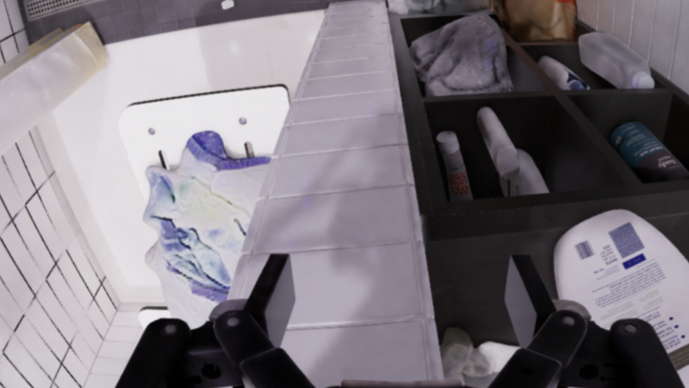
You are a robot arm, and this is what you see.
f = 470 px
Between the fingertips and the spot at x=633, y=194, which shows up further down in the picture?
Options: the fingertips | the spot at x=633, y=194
the fingertips
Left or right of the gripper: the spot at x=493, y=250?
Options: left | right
right
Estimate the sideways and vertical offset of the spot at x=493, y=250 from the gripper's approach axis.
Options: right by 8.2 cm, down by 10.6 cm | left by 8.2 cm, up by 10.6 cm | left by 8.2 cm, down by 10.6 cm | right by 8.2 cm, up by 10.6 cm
right by 8.2 cm, down by 10.6 cm
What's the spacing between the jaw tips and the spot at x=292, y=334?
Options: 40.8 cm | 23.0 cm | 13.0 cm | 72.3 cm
13.0 cm
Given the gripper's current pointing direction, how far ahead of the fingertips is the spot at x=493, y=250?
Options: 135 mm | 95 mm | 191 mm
191 mm
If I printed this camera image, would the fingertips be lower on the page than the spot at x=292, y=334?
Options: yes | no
no
